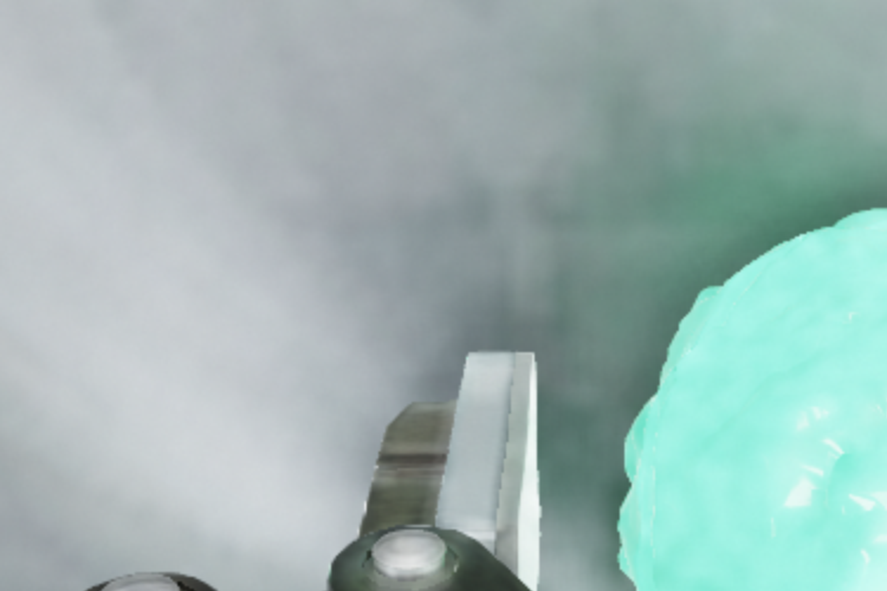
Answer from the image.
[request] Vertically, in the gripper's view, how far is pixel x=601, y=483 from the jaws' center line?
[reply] 13 mm down
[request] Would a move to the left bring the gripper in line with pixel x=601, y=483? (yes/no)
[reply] yes
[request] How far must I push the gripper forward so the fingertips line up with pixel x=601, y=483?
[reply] about 6 mm
